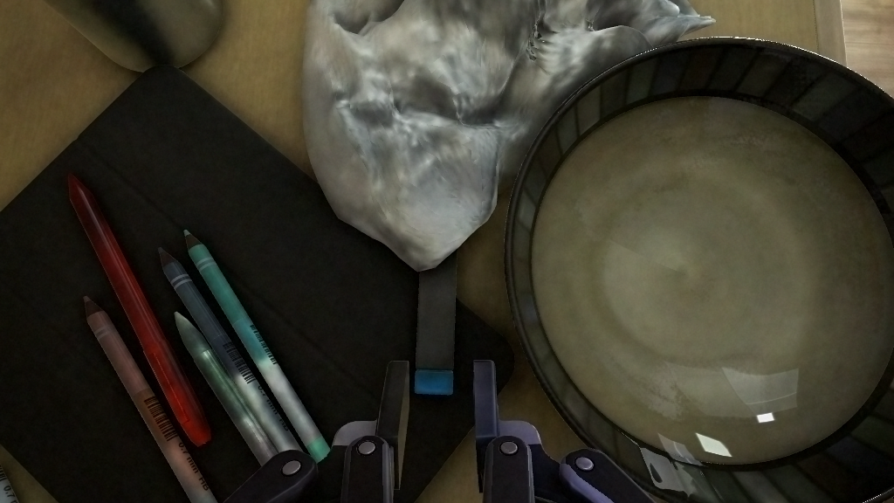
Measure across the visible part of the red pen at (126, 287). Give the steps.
True size ≈ 15.1 cm
Edges: (69, 173), (204, 443)
Apparent size = sqrt((204 - 69)^2 + (443 - 173)^2) = 302 px
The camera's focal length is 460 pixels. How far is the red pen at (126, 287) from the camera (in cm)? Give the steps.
Depth = focal length * true size / apparent size = 460 * 15.1 / 302 = 23.0 cm
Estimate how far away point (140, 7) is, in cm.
22.2
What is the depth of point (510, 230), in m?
0.190
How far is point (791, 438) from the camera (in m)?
0.204
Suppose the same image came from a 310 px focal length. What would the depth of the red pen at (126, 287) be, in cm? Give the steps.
Depth = focal length * true size / apparent size = 310 * 15.1 / 302 = 15.5 cm
